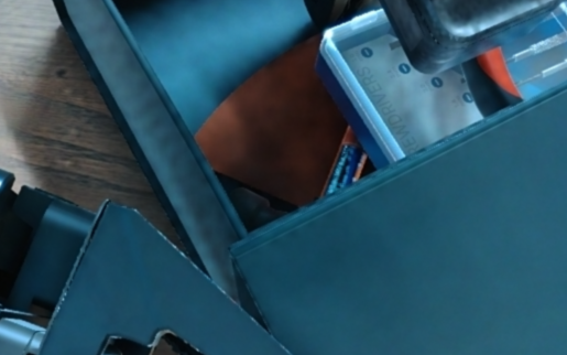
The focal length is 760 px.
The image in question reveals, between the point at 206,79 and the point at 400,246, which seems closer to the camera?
the point at 400,246

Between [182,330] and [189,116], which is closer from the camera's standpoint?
[182,330]

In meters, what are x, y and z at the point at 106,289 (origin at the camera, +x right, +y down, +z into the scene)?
(-0.025, 0.016, 0.108)

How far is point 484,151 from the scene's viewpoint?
0.573ft

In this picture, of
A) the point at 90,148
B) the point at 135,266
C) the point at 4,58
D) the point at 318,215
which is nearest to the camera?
the point at 135,266

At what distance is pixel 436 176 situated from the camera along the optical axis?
17.1 centimetres

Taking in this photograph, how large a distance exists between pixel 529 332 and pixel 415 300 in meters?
0.027

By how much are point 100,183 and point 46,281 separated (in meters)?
0.141

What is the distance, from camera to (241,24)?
0.310 metres

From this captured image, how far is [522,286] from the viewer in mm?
170

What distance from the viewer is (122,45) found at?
0.693 ft

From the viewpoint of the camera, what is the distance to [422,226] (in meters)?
0.168

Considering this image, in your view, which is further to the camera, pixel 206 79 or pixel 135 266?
pixel 206 79

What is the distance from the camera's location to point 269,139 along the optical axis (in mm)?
270

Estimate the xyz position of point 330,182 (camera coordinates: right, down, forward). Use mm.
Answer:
(15, 2, 246)

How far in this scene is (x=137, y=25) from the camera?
1.024ft

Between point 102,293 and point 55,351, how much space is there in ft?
0.033

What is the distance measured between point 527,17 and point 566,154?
38mm

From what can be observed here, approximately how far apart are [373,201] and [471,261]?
0.026m

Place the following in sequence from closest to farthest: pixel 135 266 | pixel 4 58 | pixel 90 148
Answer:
pixel 135 266
pixel 90 148
pixel 4 58

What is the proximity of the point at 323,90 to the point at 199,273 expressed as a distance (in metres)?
0.172

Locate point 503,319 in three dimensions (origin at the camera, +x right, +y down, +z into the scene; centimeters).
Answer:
(4.8, 3.1, 16.7)

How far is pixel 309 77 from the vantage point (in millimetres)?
281
